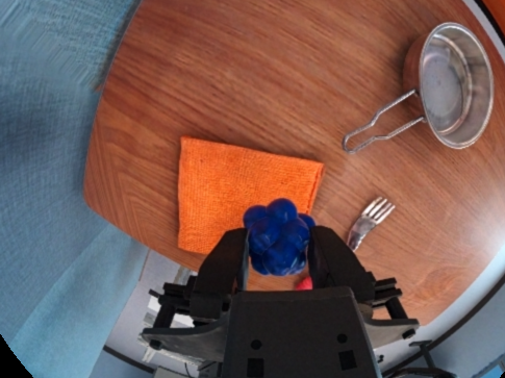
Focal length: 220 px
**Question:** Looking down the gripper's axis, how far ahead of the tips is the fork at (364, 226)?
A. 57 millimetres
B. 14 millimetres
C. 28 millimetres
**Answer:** A.

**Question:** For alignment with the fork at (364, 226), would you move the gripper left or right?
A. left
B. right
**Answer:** B.

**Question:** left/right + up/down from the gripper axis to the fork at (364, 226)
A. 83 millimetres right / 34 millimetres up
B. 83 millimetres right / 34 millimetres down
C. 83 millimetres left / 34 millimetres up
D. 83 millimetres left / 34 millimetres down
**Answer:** B.

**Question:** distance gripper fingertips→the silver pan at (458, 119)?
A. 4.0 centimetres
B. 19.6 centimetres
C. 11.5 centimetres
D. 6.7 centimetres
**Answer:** B.

